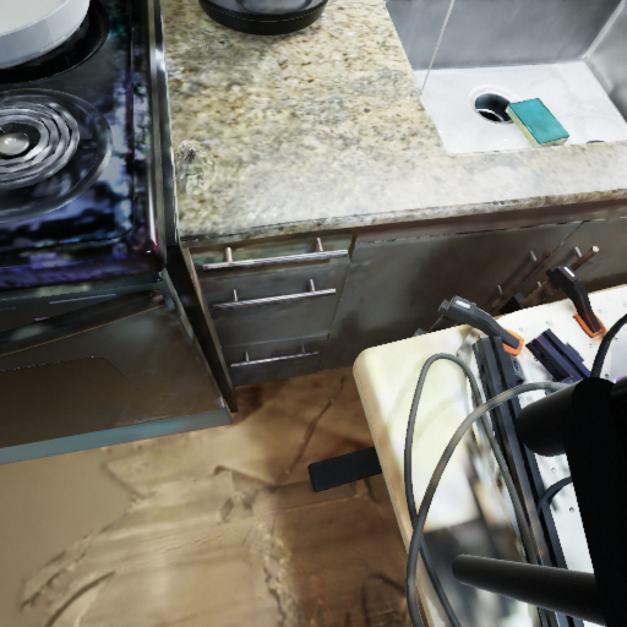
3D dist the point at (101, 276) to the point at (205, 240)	12.6 centimetres.
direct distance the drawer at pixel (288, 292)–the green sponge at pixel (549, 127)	62.0 centimetres.
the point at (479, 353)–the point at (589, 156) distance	36.9 centimetres.
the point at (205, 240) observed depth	52.1 centimetres.
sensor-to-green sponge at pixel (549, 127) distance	85.0 centimetres.
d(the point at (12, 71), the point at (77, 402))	52.5 centimetres.
